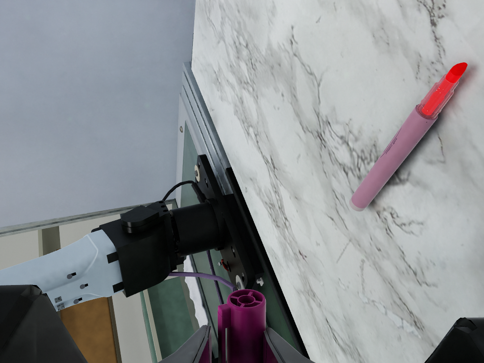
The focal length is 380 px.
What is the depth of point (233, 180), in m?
0.50
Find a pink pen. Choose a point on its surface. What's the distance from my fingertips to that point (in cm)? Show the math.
Where the fingertips would meet: pixel (243, 324), depth ≈ 12.4 cm
Pink pen: pixel (382, 167), depth ≈ 19.7 cm
Forward = object depth - fingertip depth = 19.7 - 12.4 = 7.3 cm
Right of the fingertips ≈ 7.2 cm
Down from the fingertips ≈ -5.4 cm
Distance = √(forward² + right² + down²) = √(7.3² + 7.2² + (-5.4)²) = 11.6 cm
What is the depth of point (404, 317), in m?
0.22
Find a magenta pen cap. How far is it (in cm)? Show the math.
Position in the image: (237, 312)
Edges: (217, 326), (265, 326)
Span in the image = 265 - 217 = 48 px
Actual span ≈ 1.5 cm
Distance = focal length · actual span / span in the image = 380 · 1.5 / 48 = 11.9 cm
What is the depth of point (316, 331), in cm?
33.2
